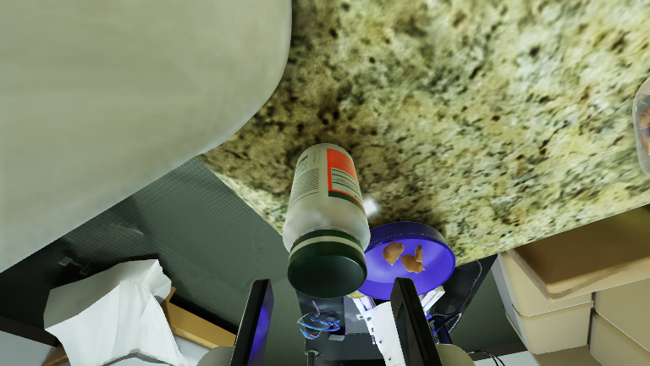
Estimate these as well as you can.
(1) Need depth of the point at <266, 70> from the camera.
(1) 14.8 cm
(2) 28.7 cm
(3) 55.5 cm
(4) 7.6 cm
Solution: 4
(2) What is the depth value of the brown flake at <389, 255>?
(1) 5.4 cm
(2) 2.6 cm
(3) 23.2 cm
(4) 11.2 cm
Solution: 3
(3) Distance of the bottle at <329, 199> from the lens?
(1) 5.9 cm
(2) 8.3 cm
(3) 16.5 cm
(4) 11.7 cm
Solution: 4
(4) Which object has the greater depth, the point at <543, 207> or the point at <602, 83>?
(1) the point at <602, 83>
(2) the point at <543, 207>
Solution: 2
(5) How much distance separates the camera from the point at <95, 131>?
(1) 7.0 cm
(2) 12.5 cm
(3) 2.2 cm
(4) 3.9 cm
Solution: 3
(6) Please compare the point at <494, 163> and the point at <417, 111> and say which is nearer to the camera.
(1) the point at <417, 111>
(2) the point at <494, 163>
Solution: 1
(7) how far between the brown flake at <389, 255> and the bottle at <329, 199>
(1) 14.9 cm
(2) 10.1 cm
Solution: 1
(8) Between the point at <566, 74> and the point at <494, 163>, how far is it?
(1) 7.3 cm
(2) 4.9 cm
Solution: 1
